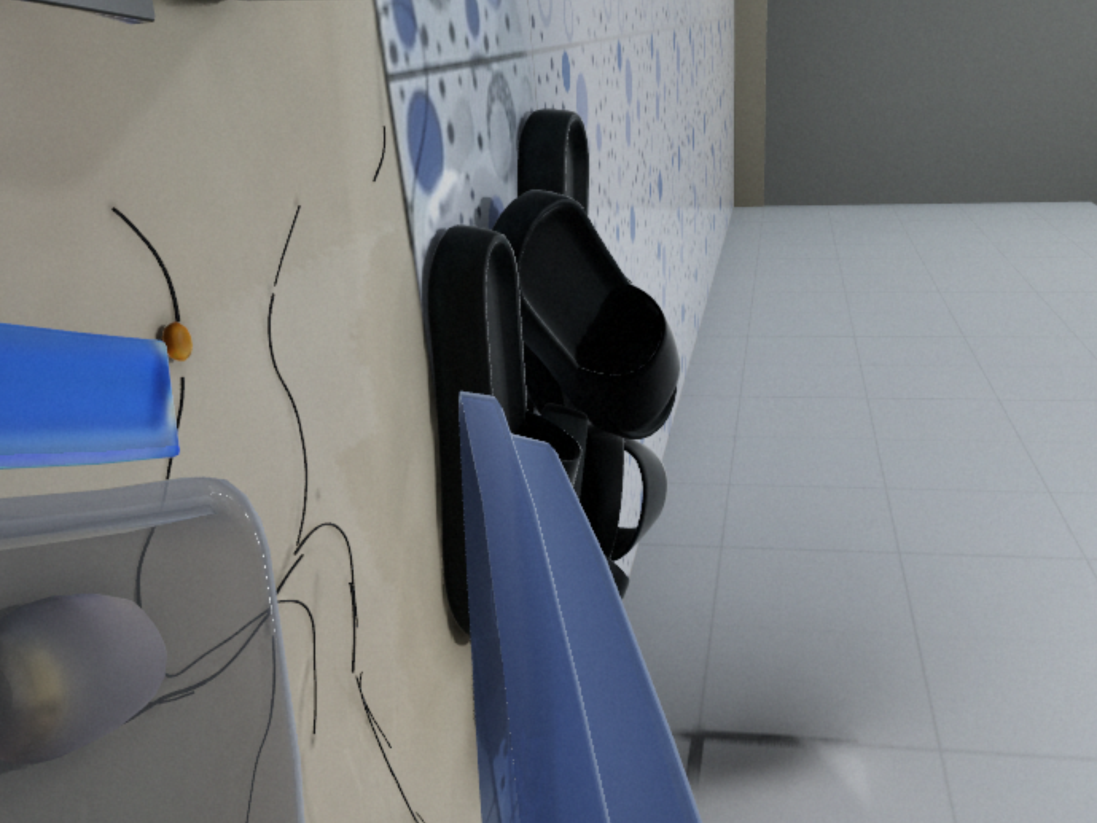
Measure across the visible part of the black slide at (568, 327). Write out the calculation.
Physical size ≈ 8.6 cm
Endpoints: (535, 354), (628, 281)
Size in the image = √((628 - 535)² + (354 - 281)²) = 118 px
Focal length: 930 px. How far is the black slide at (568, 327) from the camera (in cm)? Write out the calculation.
Depth = focal length × physical size / size in the image = 930 × 8.6 / 118 = 67.8 cm
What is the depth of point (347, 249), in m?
0.428
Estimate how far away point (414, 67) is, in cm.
50.0
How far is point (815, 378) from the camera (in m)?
1.967
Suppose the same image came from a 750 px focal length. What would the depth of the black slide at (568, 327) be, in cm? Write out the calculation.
Depth = focal length × physical size / size in the image = 750 × 8.6 / 118 = 54.7 cm
